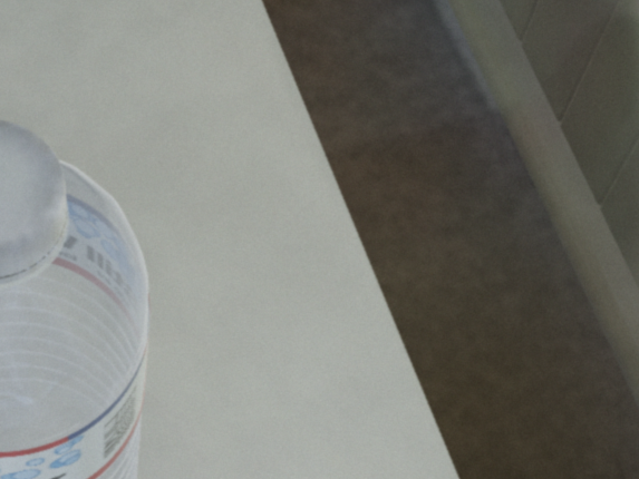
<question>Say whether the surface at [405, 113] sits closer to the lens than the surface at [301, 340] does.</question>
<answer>No.</answer>
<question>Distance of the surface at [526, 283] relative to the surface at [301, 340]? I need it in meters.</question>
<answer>0.885 metres.</answer>
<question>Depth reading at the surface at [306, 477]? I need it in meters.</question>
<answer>0.493 metres.</answer>
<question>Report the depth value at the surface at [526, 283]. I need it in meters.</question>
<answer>1.381 metres.</answer>
